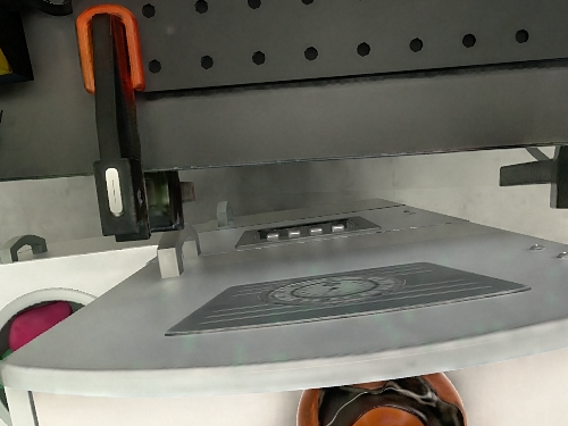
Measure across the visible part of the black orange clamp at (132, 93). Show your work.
True size: about 12.3 cm
Endpoints: (120, 5), (151, 232)
Size in pixels = sqrt((151 - 120)^2 + (232 - 5)^2) = 229 px
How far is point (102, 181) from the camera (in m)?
0.286
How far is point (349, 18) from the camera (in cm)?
30.4
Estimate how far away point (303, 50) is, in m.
0.307
